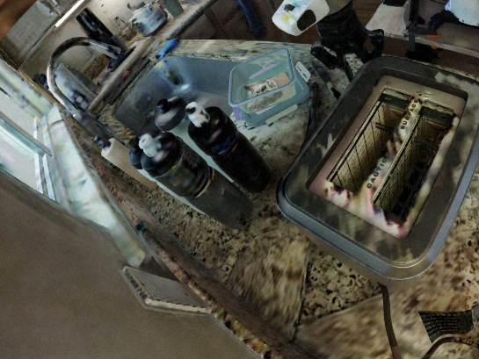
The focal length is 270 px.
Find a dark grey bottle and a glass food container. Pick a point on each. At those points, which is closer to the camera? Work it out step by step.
Dark grey bottle: at (178, 180), depth ≈ 35.7 cm
Glass food container: at (270, 65), depth ≈ 68.3 cm
Depths: 35.7 < 68.3
Closer to the camera: dark grey bottle
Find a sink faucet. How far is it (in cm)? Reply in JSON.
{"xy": [56, 91], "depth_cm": 61.8}
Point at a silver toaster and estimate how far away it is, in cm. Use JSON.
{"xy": [428, 134], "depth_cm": 34.5}
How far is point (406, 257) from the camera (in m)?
0.200
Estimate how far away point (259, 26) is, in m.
1.738
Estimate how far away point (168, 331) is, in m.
0.222
